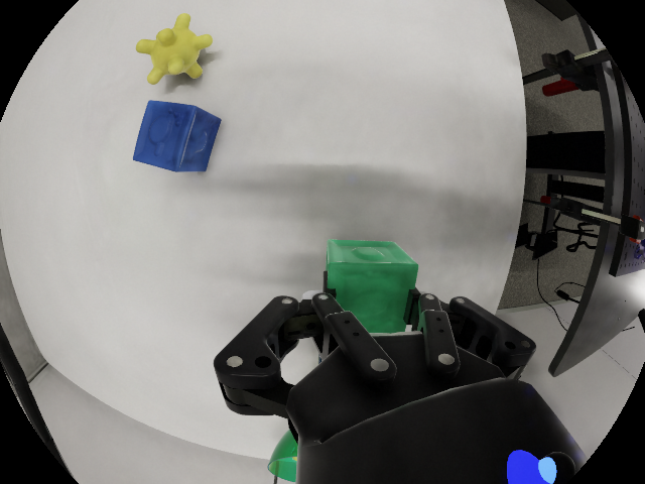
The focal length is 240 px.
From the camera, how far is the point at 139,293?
0.24 m

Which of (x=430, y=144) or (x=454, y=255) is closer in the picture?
(x=430, y=144)

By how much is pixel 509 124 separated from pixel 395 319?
255 millimetres

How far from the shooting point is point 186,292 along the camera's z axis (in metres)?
0.24

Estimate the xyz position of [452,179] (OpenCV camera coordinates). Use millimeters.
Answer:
(130, -62, 209)

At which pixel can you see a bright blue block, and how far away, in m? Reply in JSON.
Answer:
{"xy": [169, 144], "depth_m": 0.150}

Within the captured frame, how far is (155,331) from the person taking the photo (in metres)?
0.26

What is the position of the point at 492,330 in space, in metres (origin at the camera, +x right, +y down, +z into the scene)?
(0.083, 0.043, 0.089)

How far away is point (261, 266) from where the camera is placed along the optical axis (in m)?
0.23

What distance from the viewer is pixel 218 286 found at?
23.7 cm

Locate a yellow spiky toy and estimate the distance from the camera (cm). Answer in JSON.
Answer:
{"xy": [172, 50], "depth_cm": 12.7}

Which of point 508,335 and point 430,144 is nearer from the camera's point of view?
point 508,335

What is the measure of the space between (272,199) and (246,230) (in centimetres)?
4.0

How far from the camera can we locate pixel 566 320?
2.602 feet

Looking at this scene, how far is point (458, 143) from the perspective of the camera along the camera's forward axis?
7.81 inches

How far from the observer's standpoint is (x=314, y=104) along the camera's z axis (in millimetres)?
191

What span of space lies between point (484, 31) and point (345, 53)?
0.19 meters

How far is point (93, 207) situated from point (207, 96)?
0.719ft
